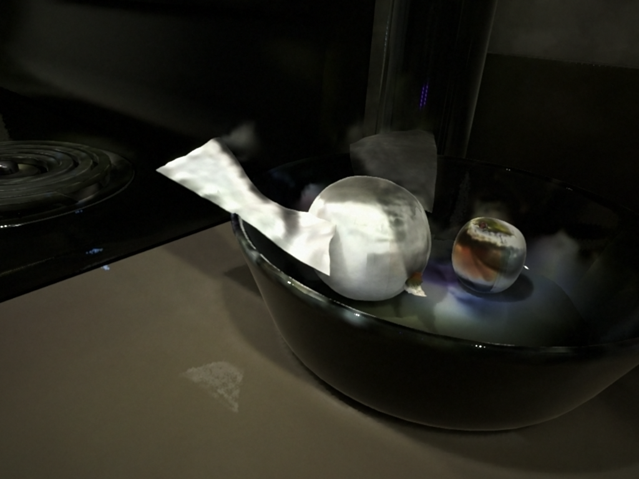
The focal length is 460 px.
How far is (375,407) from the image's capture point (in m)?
0.152

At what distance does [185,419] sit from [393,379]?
7.2 cm

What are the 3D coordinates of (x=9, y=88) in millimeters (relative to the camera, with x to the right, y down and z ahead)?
(-433, -211, 634)

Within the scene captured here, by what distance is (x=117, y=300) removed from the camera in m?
0.209

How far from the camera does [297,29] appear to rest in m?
0.328

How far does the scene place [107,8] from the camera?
1.604 ft

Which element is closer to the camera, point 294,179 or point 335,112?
point 294,179

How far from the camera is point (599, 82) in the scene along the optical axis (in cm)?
27.5

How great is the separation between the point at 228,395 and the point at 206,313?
5.1cm

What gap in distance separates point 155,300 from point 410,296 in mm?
119

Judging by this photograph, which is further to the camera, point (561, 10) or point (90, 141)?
point (90, 141)

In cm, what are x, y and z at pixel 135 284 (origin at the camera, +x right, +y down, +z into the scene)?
(-9.0, 2.2, 22.2)

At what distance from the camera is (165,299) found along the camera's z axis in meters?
0.212

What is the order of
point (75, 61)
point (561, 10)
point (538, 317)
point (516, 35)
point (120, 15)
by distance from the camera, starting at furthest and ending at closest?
point (75, 61), point (120, 15), point (516, 35), point (561, 10), point (538, 317)

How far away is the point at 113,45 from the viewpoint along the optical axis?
1.632ft

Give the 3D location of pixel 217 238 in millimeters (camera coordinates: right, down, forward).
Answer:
(-60, -1, 270)

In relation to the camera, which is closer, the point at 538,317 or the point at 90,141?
the point at 538,317

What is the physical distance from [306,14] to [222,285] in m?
0.185

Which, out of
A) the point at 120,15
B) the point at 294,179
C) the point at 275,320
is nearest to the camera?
the point at 275,320

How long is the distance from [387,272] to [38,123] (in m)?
0.475

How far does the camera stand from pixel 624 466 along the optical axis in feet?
0.477

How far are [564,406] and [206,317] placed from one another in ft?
0.462

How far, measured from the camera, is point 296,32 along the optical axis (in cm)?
33.0
